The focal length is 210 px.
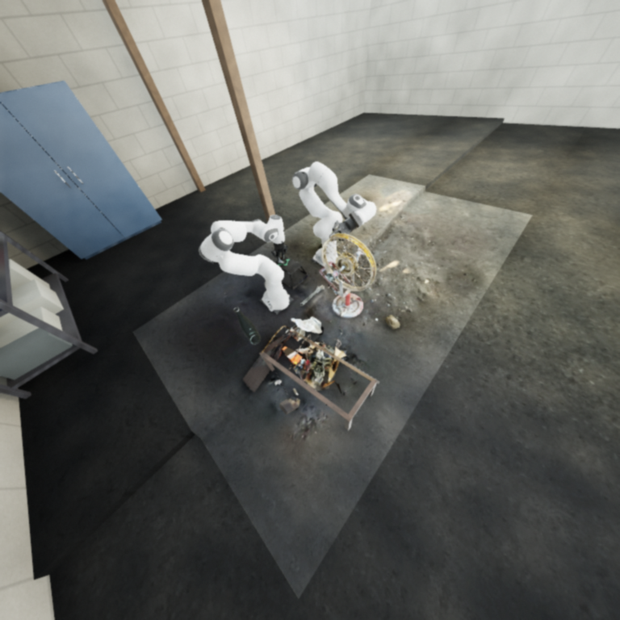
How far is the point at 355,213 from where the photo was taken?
1206 mm

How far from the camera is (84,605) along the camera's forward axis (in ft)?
2.707

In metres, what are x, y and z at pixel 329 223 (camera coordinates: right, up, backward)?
(0.138, 0.603, -1.480)

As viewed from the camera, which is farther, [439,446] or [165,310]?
[165,310]

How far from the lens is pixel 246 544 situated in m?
0.873

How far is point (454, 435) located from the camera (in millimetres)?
1014

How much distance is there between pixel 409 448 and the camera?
1.004 m

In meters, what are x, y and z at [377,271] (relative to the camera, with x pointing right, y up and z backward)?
(0.552, 0.314, -1.743)

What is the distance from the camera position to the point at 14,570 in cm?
82.1

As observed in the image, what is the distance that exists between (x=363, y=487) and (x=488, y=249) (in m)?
1.942

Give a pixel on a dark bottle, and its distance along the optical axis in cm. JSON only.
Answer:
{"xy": [251, 337], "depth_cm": 131.5}

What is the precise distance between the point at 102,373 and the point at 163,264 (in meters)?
1.095

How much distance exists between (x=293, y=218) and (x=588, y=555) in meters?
2.696

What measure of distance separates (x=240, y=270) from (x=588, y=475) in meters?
1.779

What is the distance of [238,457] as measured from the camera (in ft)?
3.490

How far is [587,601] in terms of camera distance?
0.700 metres

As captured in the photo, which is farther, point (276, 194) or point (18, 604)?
point (276, 194)

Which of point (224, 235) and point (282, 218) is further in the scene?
point (282, 218)
